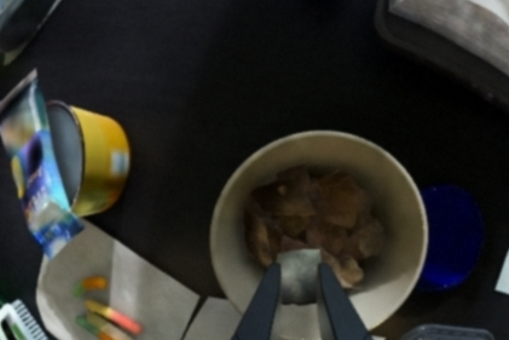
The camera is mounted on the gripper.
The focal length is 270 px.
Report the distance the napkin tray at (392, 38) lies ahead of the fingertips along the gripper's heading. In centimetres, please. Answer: About 12.4 cm.
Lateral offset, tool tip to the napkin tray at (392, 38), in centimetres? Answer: Right by 6.6 cm.
